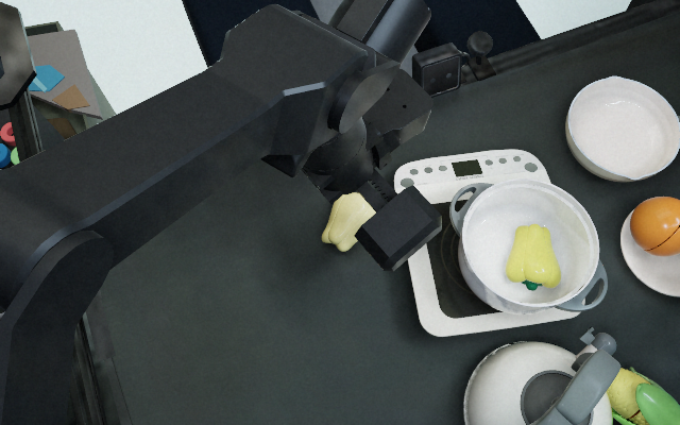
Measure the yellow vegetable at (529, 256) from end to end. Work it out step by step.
Real span: about 6.0 cm
Edges: (525, 225), (535, 289)
Span in pixels = sqrt((535 - 525)^2 + (289 - 225)^2) = 65 px
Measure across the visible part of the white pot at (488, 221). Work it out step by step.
Real span: about 12.2 cm
Edges: (458, 254), (598, 240)
Span in pixels = sqrt((598 - 458)^2 + (254 - 240)^2) = 141 px
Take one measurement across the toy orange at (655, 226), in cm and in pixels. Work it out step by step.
Real span: about 4.8 cm
Edges: (655, 197), (655, 247)
Span in pixels = 247 - 197 = 50 px
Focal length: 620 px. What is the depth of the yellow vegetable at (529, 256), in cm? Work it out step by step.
Depth = focal length * real span / span in pixels = 620 * 6.0 / 65 = 57.2 cm
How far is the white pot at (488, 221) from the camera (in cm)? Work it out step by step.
Depth = focal length * real span / span in pixels = 620 * 12.2 / 141 = 53.6 cm
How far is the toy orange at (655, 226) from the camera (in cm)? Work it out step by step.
Depth = focal length * real span / span in pixels = 620 * 4.8 / 50 = 59.5 cm
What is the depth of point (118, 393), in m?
0.569
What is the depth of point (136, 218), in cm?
23.2
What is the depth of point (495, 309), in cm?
56.4
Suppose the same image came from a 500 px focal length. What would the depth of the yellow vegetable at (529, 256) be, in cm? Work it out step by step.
Depth = focal length * real span / span in pixels = 500 * 6.0 / 65 = 46.2 cm
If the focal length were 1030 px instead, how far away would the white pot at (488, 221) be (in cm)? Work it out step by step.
Depth = focal length * real span / span in pixels = 1030 * 12.2 / 141 = 89.1 cm
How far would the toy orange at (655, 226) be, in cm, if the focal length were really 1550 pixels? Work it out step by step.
Depth = focal length * real span / span in pixels = 1550 * 4.8 / 50 = 148.8 cm
